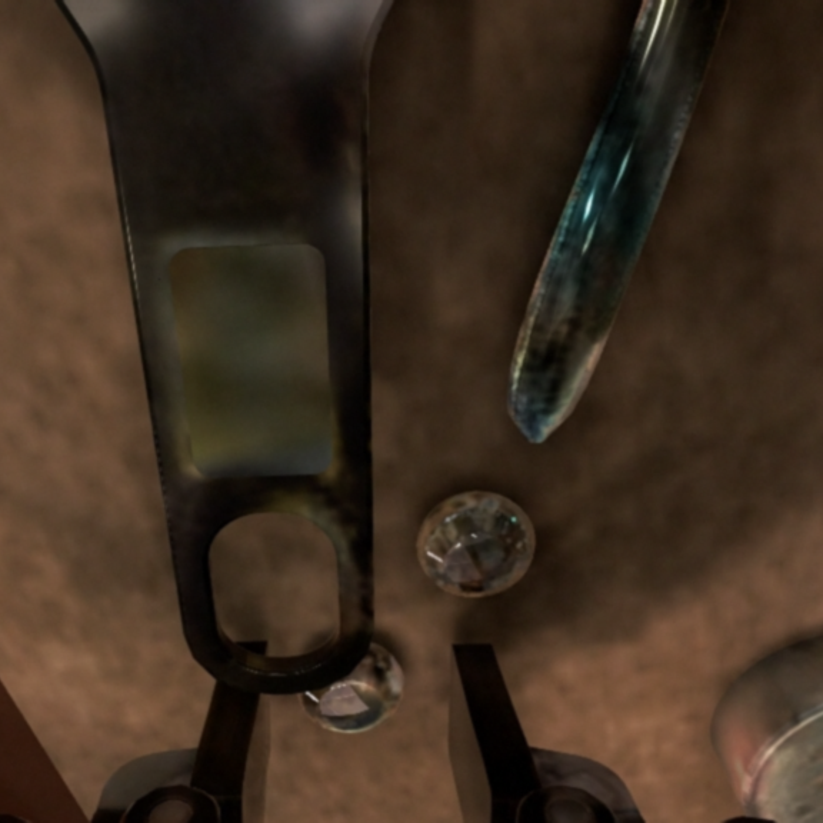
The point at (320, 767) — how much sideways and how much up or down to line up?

I'd say 0.7 cm left and 2.3 cm down.

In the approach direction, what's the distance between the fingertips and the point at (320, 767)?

1.1 cm.

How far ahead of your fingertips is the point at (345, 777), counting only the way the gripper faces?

Looks like 1.1 cm.

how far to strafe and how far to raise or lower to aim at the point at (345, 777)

0.2 cm left and 2.5 cm down in the gripper's frame.

